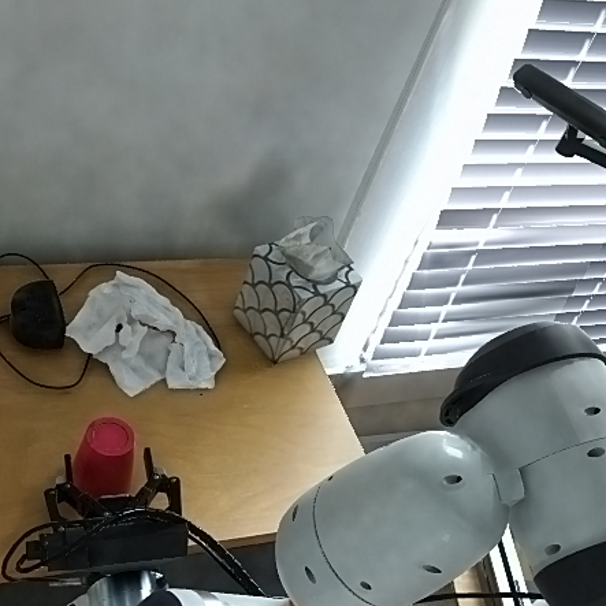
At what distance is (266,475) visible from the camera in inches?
45.72

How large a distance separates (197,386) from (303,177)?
0.389 metres

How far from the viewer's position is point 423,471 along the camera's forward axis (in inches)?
23.94

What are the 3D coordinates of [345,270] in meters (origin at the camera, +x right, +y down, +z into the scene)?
(0.055, -0.043, 1.292)

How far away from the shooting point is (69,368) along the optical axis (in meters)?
1.189

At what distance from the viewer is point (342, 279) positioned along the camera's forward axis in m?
1.276

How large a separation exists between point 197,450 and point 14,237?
0.433 meters

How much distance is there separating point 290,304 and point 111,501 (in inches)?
15.00

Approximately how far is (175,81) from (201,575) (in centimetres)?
67.8

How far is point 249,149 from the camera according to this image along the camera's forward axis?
1.355 m

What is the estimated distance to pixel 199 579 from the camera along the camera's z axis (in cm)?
127.6

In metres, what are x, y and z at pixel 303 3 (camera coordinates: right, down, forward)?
(-0.004, -0.378, 1.212)

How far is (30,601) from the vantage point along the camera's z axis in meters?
1.175

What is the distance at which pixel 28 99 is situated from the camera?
1.169 m
